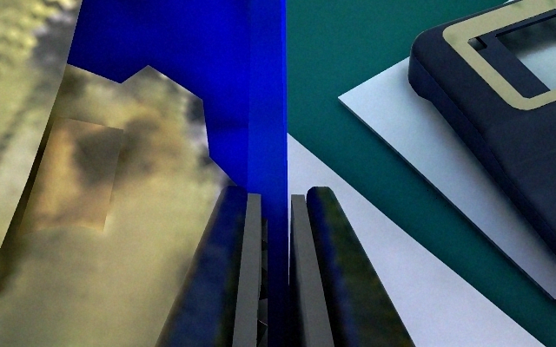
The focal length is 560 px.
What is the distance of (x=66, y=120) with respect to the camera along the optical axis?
0.105 m

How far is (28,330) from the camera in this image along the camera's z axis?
0.085 meters

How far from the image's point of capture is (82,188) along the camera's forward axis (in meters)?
0.099

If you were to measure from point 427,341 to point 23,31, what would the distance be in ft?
0.401

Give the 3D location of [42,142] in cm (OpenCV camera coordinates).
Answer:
(-4.5, -0.6, 10.7)

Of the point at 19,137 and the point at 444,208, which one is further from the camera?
the point at 444,208

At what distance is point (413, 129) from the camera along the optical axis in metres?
0.216

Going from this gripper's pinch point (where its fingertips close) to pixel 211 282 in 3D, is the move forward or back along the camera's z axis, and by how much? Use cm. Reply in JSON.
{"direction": "back", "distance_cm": 3.4}

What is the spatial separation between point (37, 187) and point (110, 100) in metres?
0.028

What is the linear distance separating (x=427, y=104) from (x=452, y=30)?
31mm

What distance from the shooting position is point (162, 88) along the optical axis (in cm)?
12.5

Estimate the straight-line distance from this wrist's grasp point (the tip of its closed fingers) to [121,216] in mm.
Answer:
30

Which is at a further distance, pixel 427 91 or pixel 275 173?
pixel 427 91

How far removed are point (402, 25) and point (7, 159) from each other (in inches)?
8.17

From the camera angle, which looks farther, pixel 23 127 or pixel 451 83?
pixel 451 83

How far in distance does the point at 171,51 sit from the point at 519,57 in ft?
0.532

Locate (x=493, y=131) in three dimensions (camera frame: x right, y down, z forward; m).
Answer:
(0.073, -0.014, 0.190)

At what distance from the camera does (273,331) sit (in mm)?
73

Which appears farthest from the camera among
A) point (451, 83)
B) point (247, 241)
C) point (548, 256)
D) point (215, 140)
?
point (451, 83)

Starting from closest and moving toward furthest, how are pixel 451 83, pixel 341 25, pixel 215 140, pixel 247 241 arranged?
1. pixel 247 241
2. pixel 215 140
3. pixel 451 83
4. pixel 341 25

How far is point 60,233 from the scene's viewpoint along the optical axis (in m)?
0.095

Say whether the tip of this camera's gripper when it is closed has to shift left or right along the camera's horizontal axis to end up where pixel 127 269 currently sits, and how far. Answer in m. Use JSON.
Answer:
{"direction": "left", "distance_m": 0.025}

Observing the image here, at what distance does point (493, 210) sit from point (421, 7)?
0.392 ft

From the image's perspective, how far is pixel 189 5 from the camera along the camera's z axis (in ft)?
0.412

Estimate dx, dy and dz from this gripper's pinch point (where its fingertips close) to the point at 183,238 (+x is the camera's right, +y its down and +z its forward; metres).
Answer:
(-0.017, -0.003, 0.011)

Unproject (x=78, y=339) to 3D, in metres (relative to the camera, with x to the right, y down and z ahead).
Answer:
(-0.030, 0.025, 0.085)

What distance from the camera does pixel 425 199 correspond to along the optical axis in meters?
0.198
